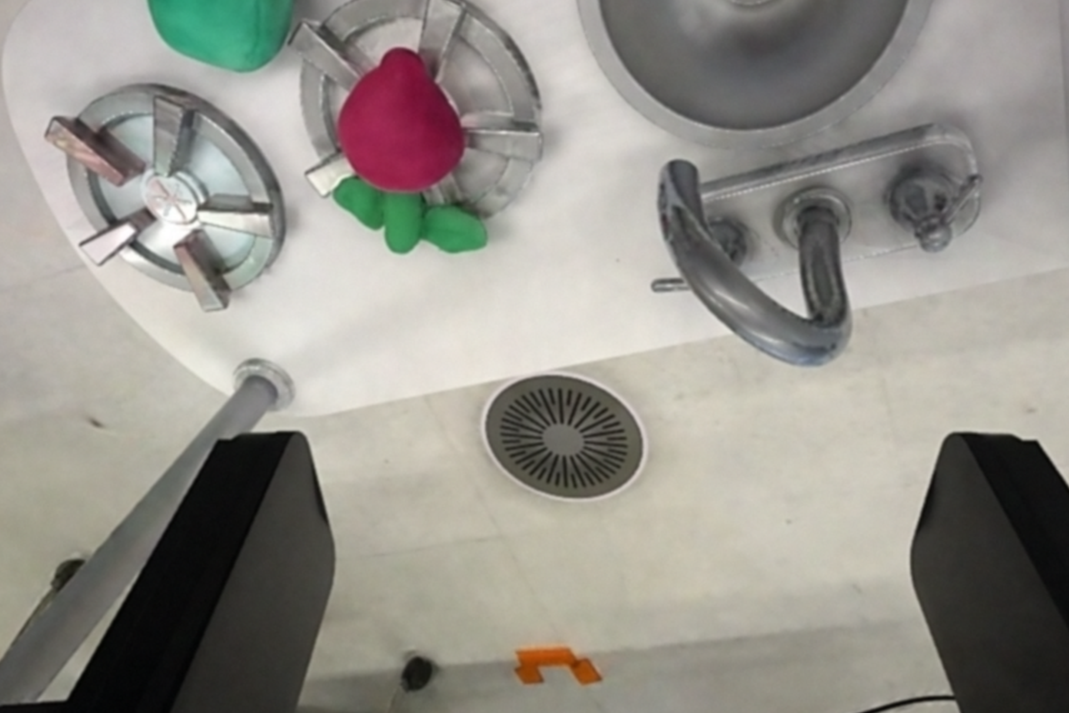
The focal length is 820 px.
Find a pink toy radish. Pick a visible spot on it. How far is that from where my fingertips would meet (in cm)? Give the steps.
Where the fingertips would meet: at (622, 458), depth ≈ 8.8 cm
Pink toy radish: at (398, 151), depth ≈ 38.8 cm
Ahead = object depth - fingertip depth = 38.8 - 8.8 = 30.0 cm
Right of the fingertips ≈ -9.5 cm
Down from the fingertips ≈ -10.2 cm
Total distance = √(ahead² + right² + down²) = √(30.0² + (-9.5)² + (-10.2)²) = 33.1 cm
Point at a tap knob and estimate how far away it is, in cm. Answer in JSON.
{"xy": [915, 196], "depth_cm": 38.5}
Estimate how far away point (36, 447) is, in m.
1.365
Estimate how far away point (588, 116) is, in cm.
43.2
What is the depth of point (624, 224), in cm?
46.4
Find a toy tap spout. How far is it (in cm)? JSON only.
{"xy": [826, 302], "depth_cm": 34.0}
